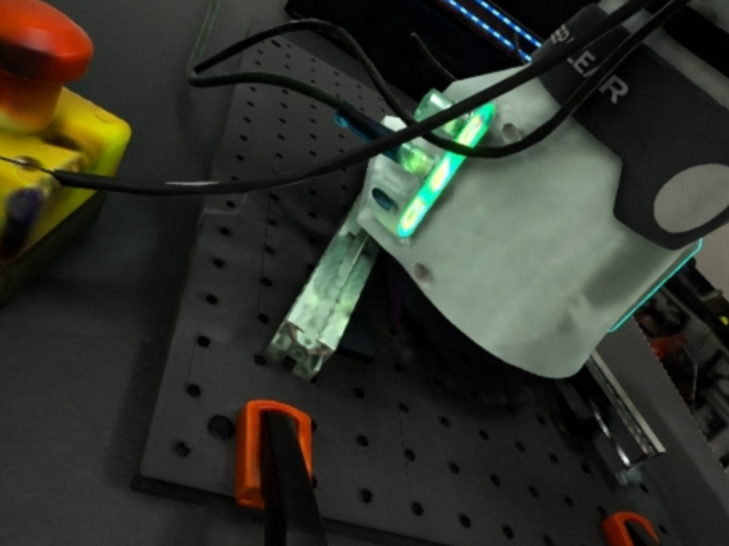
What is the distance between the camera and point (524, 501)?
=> 272 millimeters
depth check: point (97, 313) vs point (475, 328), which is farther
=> Point (475, 328)
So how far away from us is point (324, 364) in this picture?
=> 262 millimeters
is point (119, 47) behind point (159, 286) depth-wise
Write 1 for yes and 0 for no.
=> 1
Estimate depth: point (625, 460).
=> 316 millimeters
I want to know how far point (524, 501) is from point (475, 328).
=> 88 millimeters
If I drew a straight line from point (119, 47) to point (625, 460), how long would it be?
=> 413 millimeters
